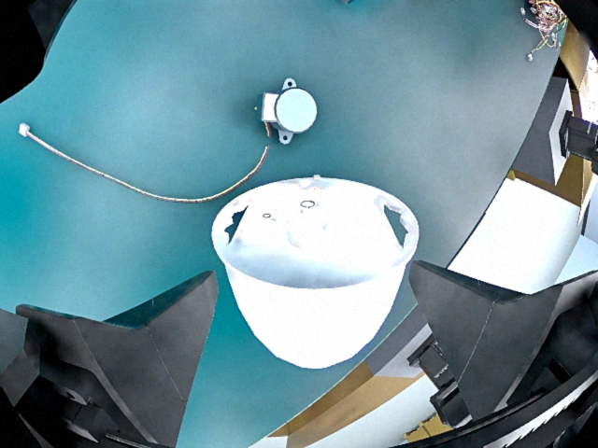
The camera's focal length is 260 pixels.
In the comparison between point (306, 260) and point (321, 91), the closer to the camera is point (306, 260).
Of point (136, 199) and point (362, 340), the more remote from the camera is point (136, 199).
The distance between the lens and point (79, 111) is 9.6cm.
